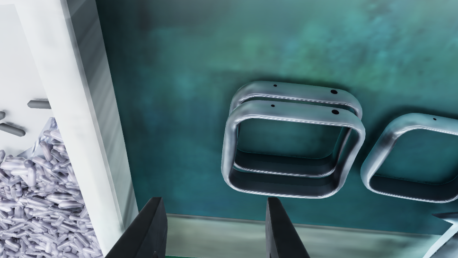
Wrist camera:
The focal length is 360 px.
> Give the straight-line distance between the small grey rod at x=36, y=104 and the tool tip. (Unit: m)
~0.070 metres
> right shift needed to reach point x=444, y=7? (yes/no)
yes
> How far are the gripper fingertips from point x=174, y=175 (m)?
~0.051 metres
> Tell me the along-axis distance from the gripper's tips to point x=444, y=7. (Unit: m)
~0.036 metres
